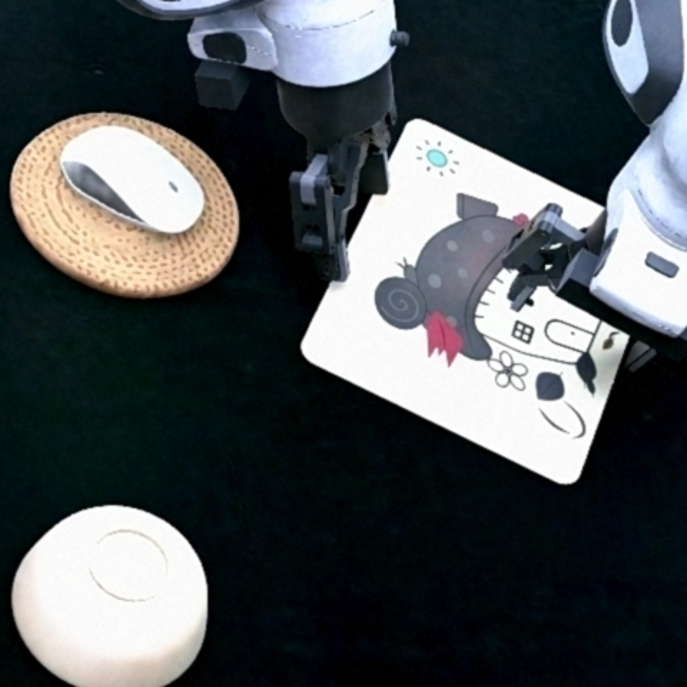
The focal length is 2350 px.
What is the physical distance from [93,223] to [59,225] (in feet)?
0.078

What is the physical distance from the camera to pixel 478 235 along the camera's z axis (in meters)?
1.676

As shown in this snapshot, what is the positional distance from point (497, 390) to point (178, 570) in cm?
31.7

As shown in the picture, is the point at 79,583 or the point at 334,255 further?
the point at 334,255

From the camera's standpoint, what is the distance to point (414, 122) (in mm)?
1724

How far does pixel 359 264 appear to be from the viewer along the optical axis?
5.326 feet

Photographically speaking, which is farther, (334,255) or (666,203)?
(334,255)

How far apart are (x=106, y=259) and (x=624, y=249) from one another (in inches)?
13.47

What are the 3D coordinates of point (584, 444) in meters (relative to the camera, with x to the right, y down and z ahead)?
(0.163, 0.068, 1.589)

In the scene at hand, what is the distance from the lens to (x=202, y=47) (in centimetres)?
151.0

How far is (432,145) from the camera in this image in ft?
5.631

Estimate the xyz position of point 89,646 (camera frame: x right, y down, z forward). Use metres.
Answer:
(-0.145, 0.173, 1.338)

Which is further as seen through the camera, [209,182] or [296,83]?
[209,182]

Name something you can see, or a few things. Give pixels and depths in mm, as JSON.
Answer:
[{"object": "white mouse", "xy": [159, 182], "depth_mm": 1562}]

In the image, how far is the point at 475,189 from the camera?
1.702 metres

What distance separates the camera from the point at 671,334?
1.460 metres

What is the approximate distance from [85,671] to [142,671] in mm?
33

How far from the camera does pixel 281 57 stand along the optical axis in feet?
4.861
